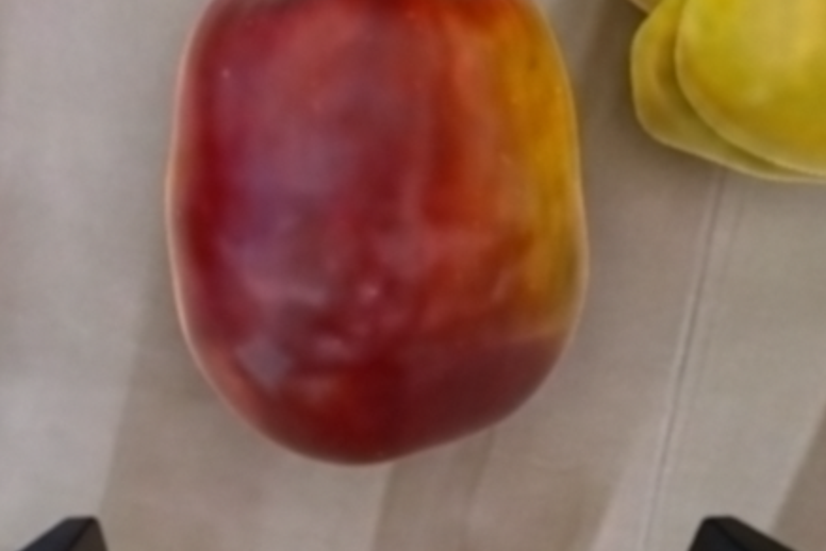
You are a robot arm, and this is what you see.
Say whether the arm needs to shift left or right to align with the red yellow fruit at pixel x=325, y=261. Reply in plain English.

Aligning the TCP with the red yellow fruit at pixel x=325, y=261 requires a shift to the left.

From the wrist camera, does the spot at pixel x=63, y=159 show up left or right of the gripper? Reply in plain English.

In the photo, the spot at pixel x=63, y=159 is found to the left of the gripper.

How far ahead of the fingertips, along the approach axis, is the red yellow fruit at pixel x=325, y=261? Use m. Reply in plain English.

Along the gripper's pointing direction, the red yellow fruit at pixel x=325, y=261 lies ahead of the fingertips by 0.024 metres.

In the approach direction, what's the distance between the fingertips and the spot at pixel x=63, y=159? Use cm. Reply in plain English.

Only counting the approach direction, the spot at pixel x=63, y=159 is forward of the fingertip plane by 9.9 centimetres.

